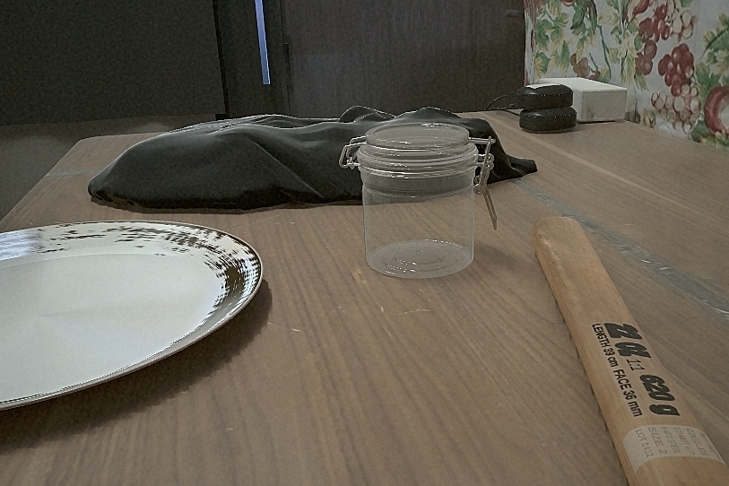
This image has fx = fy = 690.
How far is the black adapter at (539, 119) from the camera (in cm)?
89.6
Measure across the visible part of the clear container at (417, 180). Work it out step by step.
Real size ≈ 10.9 cm
Edges: (417, 122), (418, 278)
Size in the image = √((418 - 417)² + (278 - 122)²) = 156 px
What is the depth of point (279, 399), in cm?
32.1
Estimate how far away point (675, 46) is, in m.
0.84
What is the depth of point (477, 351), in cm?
36.0
